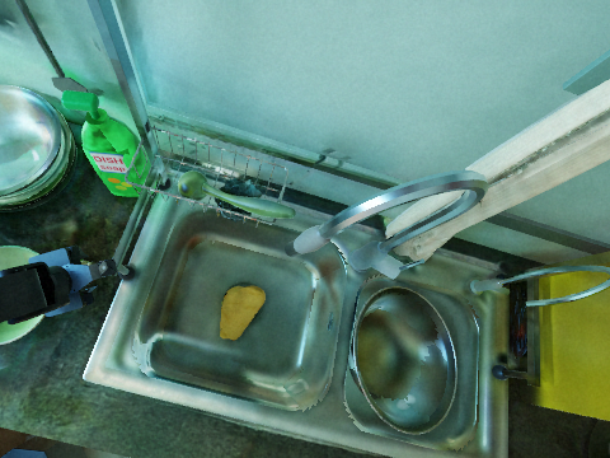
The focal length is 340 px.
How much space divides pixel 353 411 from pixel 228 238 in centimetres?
50.6

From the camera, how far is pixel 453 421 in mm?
774

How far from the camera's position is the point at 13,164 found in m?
0.610

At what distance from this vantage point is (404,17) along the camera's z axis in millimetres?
375

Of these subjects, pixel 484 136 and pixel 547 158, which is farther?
pixel 484 136

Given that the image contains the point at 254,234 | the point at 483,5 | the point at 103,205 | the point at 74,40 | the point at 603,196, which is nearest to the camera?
the point at 483,5

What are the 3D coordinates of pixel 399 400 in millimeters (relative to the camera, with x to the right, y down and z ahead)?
(210, 390, 793)

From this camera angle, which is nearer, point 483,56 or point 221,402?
point 483,56

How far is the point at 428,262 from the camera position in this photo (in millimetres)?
820

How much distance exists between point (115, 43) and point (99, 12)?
40mm

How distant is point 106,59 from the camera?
509 millimetres

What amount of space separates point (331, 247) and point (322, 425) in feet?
1.175

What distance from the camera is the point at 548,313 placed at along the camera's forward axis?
2.522 feet

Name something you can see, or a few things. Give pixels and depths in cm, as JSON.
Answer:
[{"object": "steel basin", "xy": [407, 379], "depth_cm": 83.5}, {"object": "chrome tap", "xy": [315, 237], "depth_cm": 44.5}]

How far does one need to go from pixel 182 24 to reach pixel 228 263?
574 millimetres

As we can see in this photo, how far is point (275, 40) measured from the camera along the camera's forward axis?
1.400ft

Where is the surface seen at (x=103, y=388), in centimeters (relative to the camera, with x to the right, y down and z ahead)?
(-36.8, 29.0, 57.9)

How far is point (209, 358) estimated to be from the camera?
2.594ft
